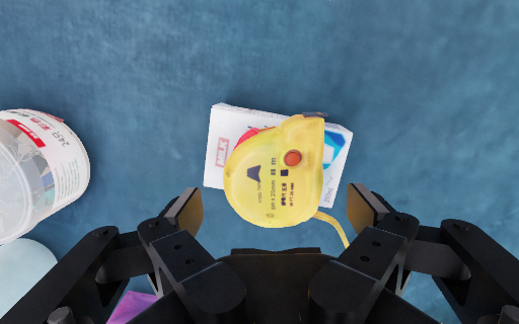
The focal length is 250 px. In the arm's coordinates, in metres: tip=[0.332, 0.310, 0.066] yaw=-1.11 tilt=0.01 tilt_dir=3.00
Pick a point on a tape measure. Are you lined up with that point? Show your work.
Tape measure: at (290, 162)
Spot straight below the gripper: (273, 190)
Gap right in the picture ≈ 0.011 m
Gap up in the picture ≈ 0.018 m
Picture right, in the arm's axes = (cos(yaw), sin(yaw)) = (cos(-1.11), sin(-1.11)) = (0.445, -0.896)
Picture up, in the arm's axes = (-sin(yaw), cos(yaw)) = (0.896, 0.445)
Move = gap right × picture right + gap up × picture up = 0.011 × (0.445, -0.896) + 0.018 × (0.896, 0.445) = (0.021, -0.002) m
New position = tip + move = (0.332, 0.310) + (0.021, -0.002) = (0.353, 0.308) m
Distance to move = √(0.021² + (-0.002)²) = 0.021 m
Lined up (within 0.02 m)? 0.021 ≥ 0.02, so no
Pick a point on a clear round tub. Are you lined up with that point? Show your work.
Clear round tub: at (35, 132)
Spot straight below the gripper: (273, 190)
Gap right in the picture ≈ -0.188 m
Gap up in the picture ≈ 0.037 m
Picture right, in the arm's axes = (cos(yaw), sin(yaw)) = (cos(-1.11), sin(-1.11)) = (0.445, -0.896)
Picture up, in the arm's axes = (-sin(yaw), cos(yaw)) = (0.896, 0.445)
Move = gap right × picture right + gap up × picture up = -0.188 × (0.445, -0.896) + 0.037 × (0.896, 0.445) = (-0.051, 0.185) m
New position = tip + move = (0.332, 0.310) + (-0.051, 0.185) = (0.281, 0.495) m
Distance to move = √((-0.051)² + 0.185²) = 0.192 m
Lined up (within 0.02 m)? 0.192 ≥ 0.02, so no
